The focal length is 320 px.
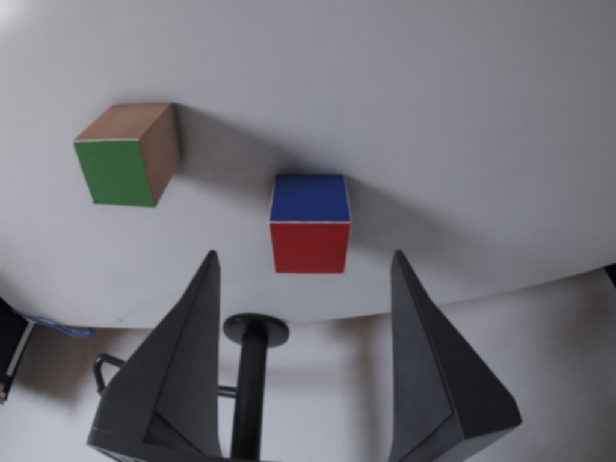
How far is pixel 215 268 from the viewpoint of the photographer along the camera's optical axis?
0.401 ft

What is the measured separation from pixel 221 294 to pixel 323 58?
0.691ft

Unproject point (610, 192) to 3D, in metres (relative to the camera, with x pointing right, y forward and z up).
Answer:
(0.258, 0.180, 0.033)

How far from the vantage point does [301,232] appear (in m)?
0.15

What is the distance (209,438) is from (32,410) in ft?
1.98

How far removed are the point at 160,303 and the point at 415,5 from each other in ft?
1.03

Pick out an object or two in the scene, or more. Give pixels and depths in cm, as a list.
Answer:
- wooden cube [128,175]: 12.9 cm
- toy cube [311,213]: 15.5 cm

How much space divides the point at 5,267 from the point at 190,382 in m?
0.37

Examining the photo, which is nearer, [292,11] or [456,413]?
[456,413]

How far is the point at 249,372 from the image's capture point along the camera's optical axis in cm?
26.5

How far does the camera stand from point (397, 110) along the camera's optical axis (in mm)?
151

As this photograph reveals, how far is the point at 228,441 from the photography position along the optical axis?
326mm

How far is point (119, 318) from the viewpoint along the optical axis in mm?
315

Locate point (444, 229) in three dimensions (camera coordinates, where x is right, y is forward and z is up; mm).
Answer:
(98, 212, 1)

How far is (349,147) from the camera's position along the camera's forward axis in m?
0.17

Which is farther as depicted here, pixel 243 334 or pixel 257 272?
pixel 243 334

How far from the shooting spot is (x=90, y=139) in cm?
11.5

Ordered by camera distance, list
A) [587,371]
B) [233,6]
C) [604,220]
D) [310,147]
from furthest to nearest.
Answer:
1. [587,371]
2. [604,220]
3. [310,147]
4. [233,6]
